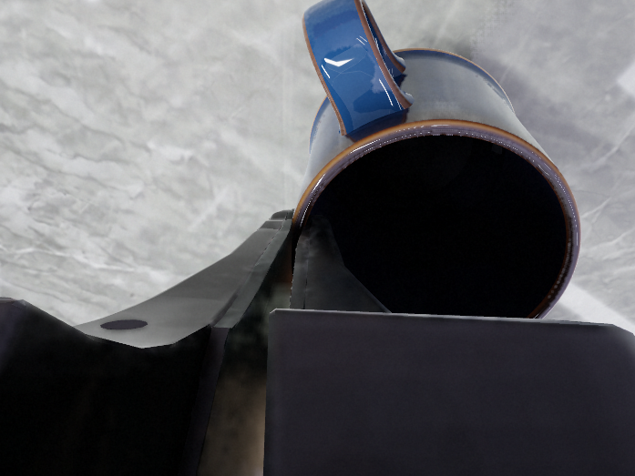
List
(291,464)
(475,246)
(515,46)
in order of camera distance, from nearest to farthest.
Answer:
1. (291,464)
2. (475,246)
3. (515,46)

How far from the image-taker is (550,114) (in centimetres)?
21.9

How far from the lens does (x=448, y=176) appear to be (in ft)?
0.645

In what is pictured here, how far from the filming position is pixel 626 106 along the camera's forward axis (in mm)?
215

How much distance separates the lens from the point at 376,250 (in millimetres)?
183

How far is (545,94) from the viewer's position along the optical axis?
0.705 ft

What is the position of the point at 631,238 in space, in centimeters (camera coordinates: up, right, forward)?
(0.0, 13.7, 24.8)

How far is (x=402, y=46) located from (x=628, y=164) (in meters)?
0.104

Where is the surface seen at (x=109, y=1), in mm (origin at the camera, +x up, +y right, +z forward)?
(84, -73, 207)

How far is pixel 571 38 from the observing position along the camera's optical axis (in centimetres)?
20.3

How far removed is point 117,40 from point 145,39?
1.1cm

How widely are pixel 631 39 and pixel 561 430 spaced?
217 mm

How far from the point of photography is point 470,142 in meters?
0.189

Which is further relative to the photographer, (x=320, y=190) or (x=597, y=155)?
(x=597, y=155)

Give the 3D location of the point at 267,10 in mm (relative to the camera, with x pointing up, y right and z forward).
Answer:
(81, -18, 205)

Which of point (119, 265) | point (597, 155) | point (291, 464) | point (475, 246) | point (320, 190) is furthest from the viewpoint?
point (119, 265)

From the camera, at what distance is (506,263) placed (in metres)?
0.159

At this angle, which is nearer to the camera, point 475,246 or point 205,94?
point 475,246

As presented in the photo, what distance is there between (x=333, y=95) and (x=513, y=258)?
7.1cm

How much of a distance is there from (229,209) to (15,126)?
0.296 ft

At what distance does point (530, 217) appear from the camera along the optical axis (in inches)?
6.02

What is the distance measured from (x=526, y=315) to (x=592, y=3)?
122mm

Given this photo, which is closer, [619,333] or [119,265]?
[619,333]
